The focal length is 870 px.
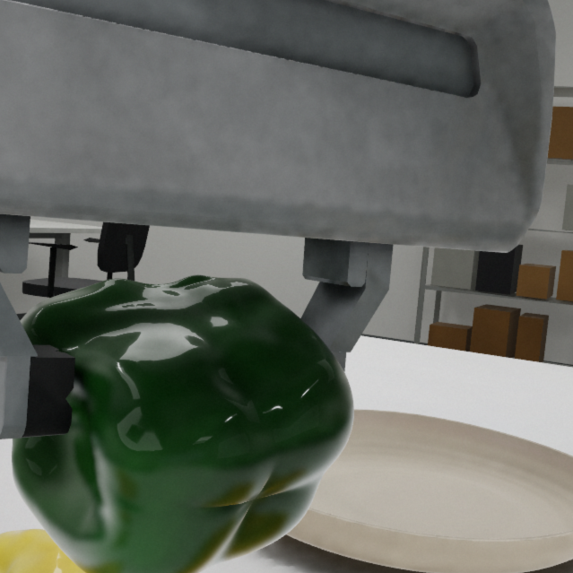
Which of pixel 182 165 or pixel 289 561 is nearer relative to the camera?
pixel 182 165

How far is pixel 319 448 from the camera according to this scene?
0.563 ft

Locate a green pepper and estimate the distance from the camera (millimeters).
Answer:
(221, 456), 158 millimeters

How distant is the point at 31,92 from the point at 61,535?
9.3 cm

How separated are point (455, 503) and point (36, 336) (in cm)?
34.9

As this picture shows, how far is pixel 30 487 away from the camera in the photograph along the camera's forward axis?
0.20 m

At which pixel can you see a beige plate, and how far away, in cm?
(508, 511), 48.9 cm

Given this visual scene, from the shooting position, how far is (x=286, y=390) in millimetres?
172

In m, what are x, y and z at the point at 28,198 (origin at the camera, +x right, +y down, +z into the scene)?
(-0.049, -0.017, 0.167)

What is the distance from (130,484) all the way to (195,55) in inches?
3.47

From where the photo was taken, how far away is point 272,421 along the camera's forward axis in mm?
166

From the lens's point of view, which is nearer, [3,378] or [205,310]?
[3,378]

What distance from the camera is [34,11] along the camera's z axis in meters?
0.16

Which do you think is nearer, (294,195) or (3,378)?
(3,378)

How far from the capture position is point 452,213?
0.22 metres

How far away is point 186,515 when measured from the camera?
6.34 inches

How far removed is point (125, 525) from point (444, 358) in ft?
2.98

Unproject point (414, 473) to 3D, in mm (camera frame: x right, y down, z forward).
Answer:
(82, 119, 547)

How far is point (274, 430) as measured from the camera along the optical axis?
16.6 centimetres
